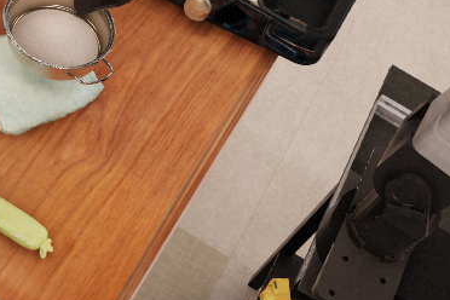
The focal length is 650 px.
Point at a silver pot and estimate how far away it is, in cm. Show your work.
Pixel: (61, 47)
Opposite edges: (2, 18), (116, 35)
Apparent size = √((116 - 2)² + (35 - 18)²) = 115 px
True size ≈ 10.0 cm
Depth = focal length · true size / apparent size = 650 · 10.0 / 115 = 56.5 cm
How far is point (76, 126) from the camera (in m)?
0.621
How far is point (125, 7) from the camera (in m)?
0.714
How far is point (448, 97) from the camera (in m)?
0.488
